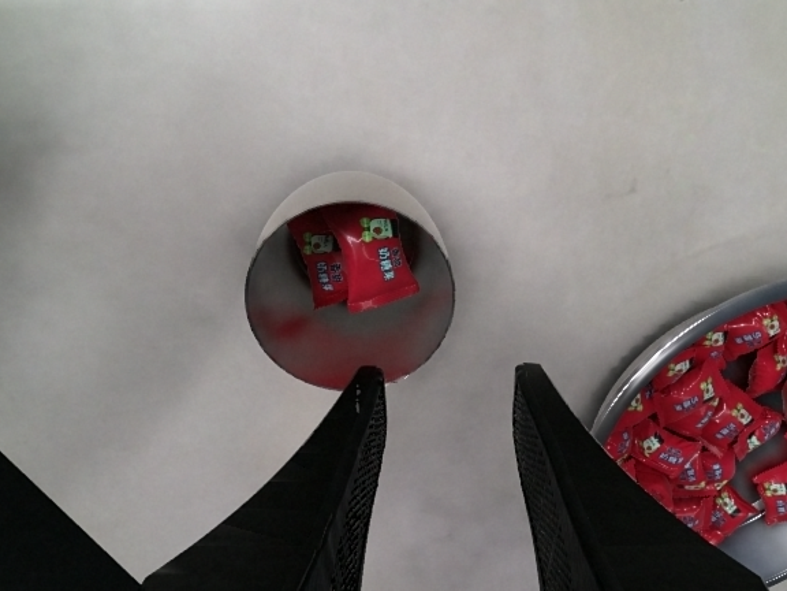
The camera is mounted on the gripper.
Q: Side of the spot at pixel (611, 402) with respect to the end effector: left or right? Reply in plain English.
A: Right, no doubt.
Q: How far are the pincers' tips from the red candy at (749, 439)? I need it in cm. Reply in plain English.
A: 25.9cm, roughly.
Q: Estimate the left/right move needed to align the gripper with the spot at pixel (682, 331). I need it in cm. Reply in plain English.
A: Approximately 11.3cm right.
Q: If the gripper moves 10cm in the direction it points, is it still short of the spot at pixel (611, 402), or not?
A: Nope.
Q: Am I supposed to move up or down in my camera frame to point at the spot at pixel (611, 402)? Reply in plain English.
A: It has to go down to point at the spot at pixel (611, 402).
Q: How far forward, along the gripper's axis, is the spot at pixel (682, 331) from the tips of the jaws? I need it in cm. Reply in plain English.
A: That'd be 8.8cm.
